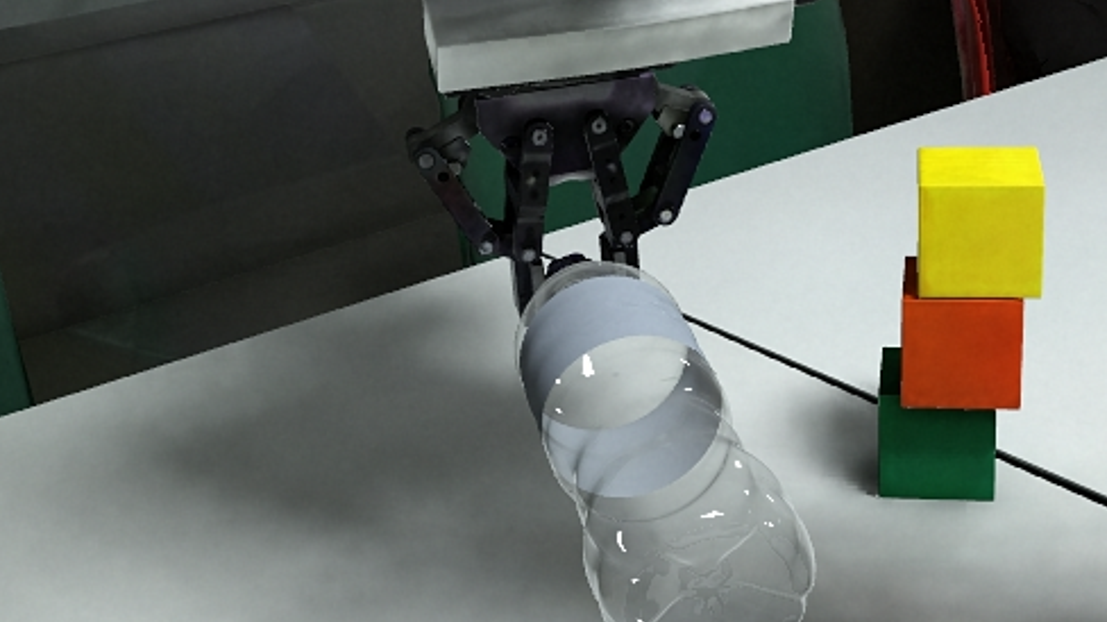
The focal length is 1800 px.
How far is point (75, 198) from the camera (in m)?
1.945
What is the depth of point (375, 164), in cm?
216.1
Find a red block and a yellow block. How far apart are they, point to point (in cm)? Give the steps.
Red block: pixel (976, 364), depth ≈ 73.9 cm
Yellow block: pixel (978, 185), depth ≈ 71.2 cm
Difference in the image plane ≈ 7.3 cm
Depth difference = 73.9 - 71.2 = 2.7 cm
Distance = √(difference in the image plane² + depth difference²) = √(7.3² + 2.7²) = 7.8 cm
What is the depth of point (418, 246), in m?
2.078
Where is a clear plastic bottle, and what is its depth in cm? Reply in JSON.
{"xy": [654, 459], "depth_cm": 60.6}
